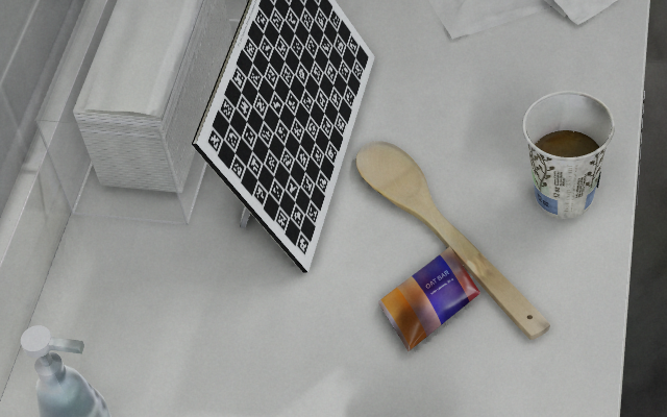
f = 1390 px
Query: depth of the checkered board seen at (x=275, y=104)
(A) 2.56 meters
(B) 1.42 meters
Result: (B)
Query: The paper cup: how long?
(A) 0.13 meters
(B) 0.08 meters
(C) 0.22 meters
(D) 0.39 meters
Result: (A)
